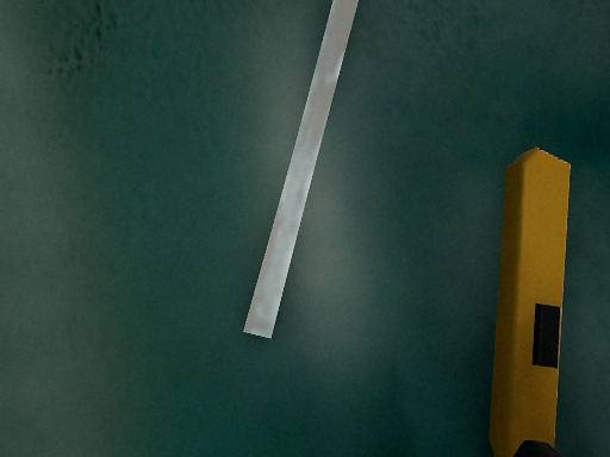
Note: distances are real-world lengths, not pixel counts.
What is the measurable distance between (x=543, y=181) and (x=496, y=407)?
7.3 centimetres

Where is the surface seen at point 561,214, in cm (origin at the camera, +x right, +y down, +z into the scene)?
(8.2, -0.4, 9.9)

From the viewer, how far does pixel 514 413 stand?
9.1 centimetres

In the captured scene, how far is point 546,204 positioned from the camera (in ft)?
0.324

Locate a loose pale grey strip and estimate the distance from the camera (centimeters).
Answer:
(342, 19), 10.9 centimeters

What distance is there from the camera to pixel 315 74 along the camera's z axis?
11.0 cm

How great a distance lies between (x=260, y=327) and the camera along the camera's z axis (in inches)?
3.71

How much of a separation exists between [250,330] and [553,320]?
3.54 inches

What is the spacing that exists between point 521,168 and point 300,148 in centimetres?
7.3

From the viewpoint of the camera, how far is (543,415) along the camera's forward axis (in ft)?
0.299

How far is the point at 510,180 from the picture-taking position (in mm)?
106

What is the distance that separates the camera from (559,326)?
0.300 ft

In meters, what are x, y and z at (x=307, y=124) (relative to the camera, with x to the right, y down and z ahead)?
(0.001, -0.037, 0.109)

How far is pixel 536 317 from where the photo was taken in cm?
9.3

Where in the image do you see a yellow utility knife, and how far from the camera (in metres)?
[542,171], 0.100 metres

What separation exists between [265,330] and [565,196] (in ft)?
0.342
